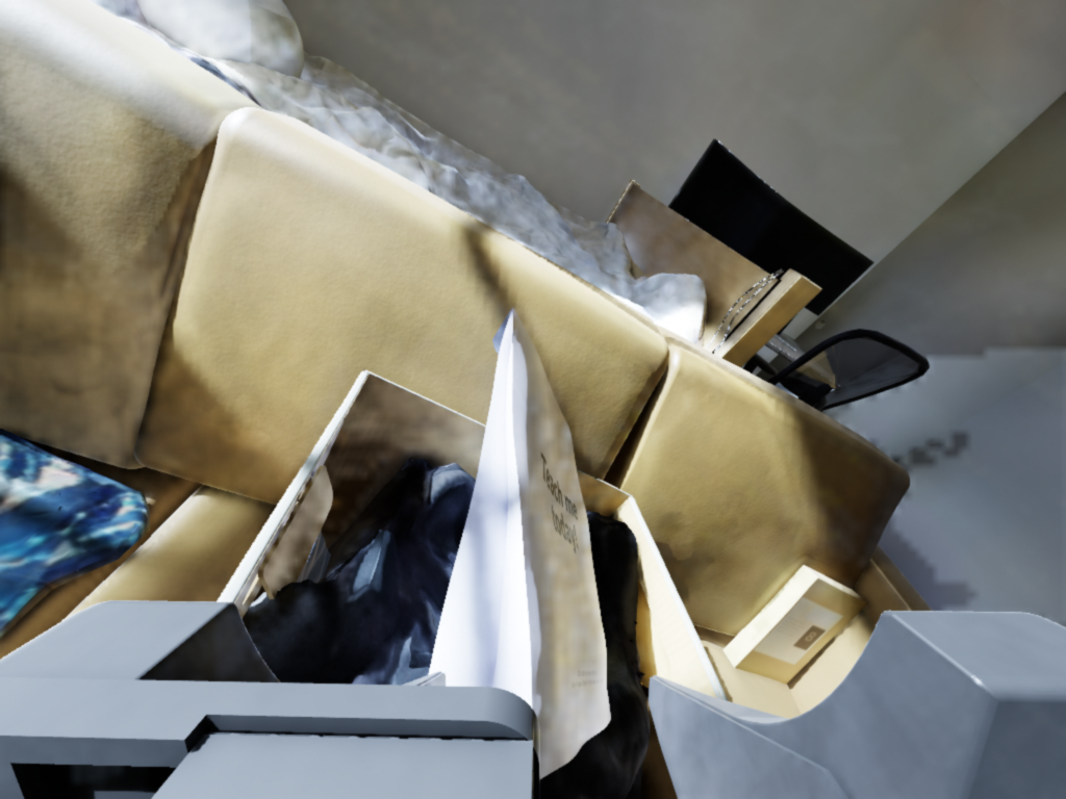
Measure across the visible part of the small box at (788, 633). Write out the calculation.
True size ≈ 23.3 cm
Endpoints: (751, 673), (837, 582)
Size in pixels = √((837 − 751)² + (673 − 582)²) = 125 px
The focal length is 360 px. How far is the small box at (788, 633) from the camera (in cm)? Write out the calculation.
Depth = focal length × true size / size in pixels = 360 × 23.3 / 125 = 67.1 cm
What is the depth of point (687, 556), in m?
0.605
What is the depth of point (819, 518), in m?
0.622
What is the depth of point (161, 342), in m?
0.397
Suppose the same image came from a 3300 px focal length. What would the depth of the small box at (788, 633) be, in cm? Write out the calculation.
Depth = focal length × true size / size in pixels = 3300 × 23.3 / 125 = 615.1 cm
